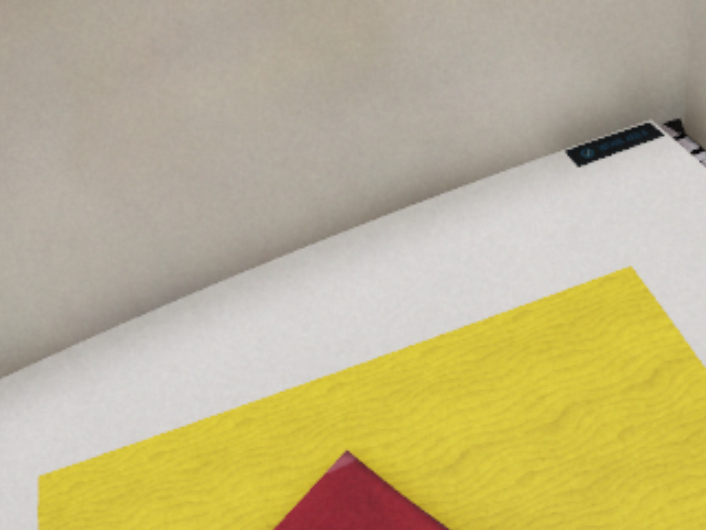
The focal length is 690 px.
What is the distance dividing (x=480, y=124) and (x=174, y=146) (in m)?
0.280

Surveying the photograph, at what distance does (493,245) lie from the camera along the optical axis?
0.602m

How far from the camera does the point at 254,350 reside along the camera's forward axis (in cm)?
58.3

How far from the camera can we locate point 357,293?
600 millimetres

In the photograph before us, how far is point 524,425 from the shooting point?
375 millimetres

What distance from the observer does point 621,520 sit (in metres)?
0.320

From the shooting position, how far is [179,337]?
2.023ft

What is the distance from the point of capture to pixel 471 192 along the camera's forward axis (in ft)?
2.161

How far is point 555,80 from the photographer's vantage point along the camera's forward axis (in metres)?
0.620

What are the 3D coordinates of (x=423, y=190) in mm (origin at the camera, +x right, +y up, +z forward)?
(67, 72, 660)

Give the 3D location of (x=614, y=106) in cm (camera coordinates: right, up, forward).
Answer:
(26.5, 16.7, 65.8)

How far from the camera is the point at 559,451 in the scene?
0.358 metres

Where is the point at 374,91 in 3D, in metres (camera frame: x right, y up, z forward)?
(0.016, 0.149, 0.579)

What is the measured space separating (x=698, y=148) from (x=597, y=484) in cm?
46.0
